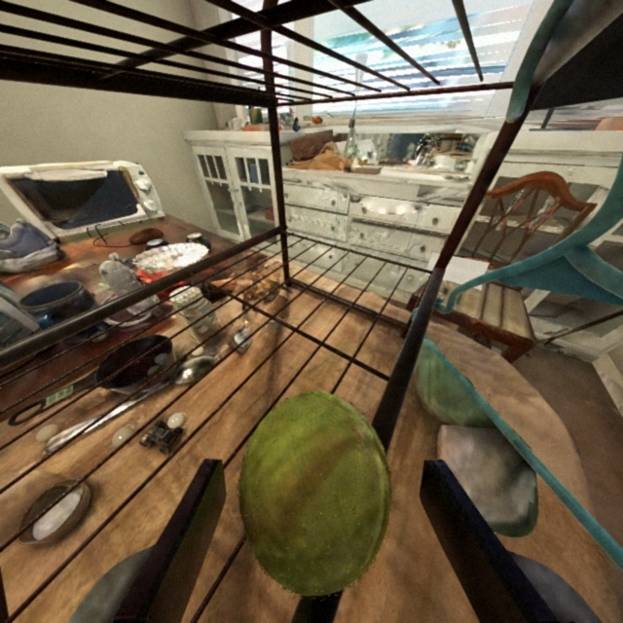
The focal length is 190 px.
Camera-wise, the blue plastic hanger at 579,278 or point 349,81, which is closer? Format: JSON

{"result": "blue plastic hanger at 579,278"}

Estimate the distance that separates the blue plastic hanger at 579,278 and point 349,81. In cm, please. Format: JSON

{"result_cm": 20.9}

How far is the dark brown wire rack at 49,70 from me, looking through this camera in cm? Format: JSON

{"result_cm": 13.0}

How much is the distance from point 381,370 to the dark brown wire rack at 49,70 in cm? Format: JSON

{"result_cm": 42.7}

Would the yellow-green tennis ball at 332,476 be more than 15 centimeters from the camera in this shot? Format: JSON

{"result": false}

